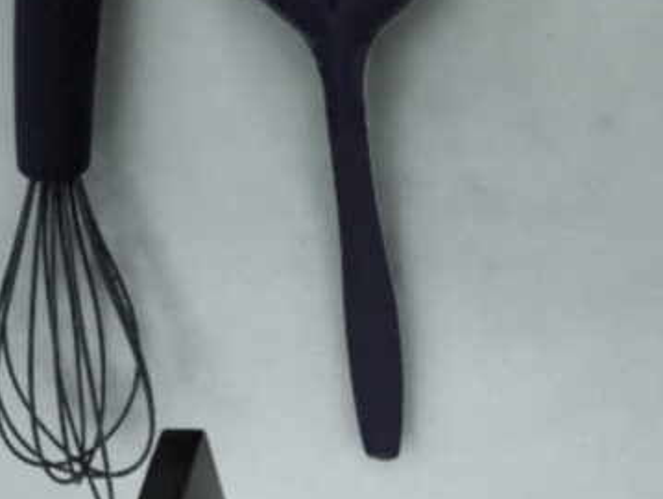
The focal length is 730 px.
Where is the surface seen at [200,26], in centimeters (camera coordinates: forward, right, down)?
(18.5, -3.5, -5.8)

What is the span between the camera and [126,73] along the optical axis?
0.20 m

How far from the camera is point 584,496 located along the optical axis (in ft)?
0.91

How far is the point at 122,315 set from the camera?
21.7 cm

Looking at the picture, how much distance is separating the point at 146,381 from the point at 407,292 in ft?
0.29

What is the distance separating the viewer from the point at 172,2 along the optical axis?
182mm

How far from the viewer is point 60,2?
15.9 centimetres

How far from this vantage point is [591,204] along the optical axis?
197 millimetres

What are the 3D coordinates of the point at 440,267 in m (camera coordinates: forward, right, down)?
(0.219, 0.033, 0.005)

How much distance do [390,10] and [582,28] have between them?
0.166ft

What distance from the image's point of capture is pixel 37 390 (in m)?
0.29

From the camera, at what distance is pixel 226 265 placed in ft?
0.76

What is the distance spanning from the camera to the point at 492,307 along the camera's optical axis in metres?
0.23

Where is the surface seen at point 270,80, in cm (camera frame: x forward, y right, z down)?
(19.1, -1.7, -4.5)
